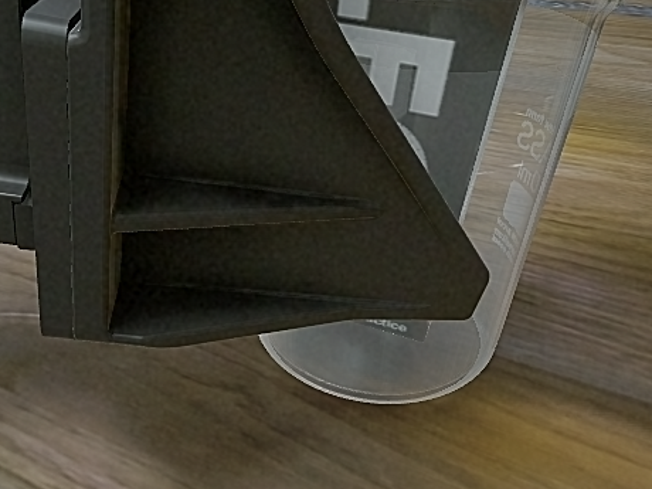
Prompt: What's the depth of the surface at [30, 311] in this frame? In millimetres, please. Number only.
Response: 186

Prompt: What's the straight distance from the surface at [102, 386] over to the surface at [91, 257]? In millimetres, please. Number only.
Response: 87

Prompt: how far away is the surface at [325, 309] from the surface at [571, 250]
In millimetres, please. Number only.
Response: 130

